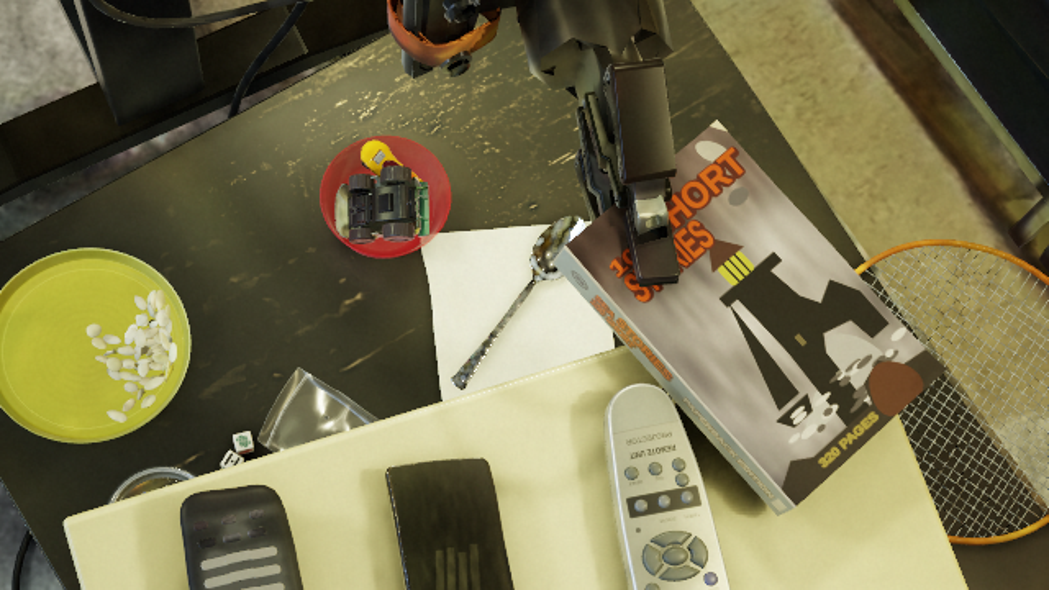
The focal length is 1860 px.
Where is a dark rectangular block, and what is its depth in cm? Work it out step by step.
Position in the image: (459, 497)
Endpoints: (396, 538), (501, 518)
Size in the image = √((501 − 396)² + (538 − 518)²) = 107 px
Real size ≈ 5.2 cm
Distance from the camera = focal length × real size / size in the image = 1860 × 5.2 / 107 = 90.4 cm
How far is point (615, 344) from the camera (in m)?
1.733
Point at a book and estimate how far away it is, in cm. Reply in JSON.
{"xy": [756, 300], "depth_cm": 92.6}
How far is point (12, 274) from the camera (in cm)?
169.3
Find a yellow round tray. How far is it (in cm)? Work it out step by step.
Position in the image: (45, 344)
Endpoints: (95, 247), (95, 442)
Size in the image = 442 − 247 = 195 px
Real size ≈ 17.8 cm
Distance from the camera = focal length × real size / size in the image = 1860 × 17.8 / 195 = 169.8 cm
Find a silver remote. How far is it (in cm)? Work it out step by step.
Position in the image: (656, 505)
Endpoints: (611, 501), (703, 482)
Size in the image = √((703 − 611)² + (501 − 482)²) = 94 px
Real size ≈ 4.6 cm
Distance from the camera = focal length × real size / size in the image = 1860 × 4.6 / 94 = 91.0 cm
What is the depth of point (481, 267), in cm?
173.8
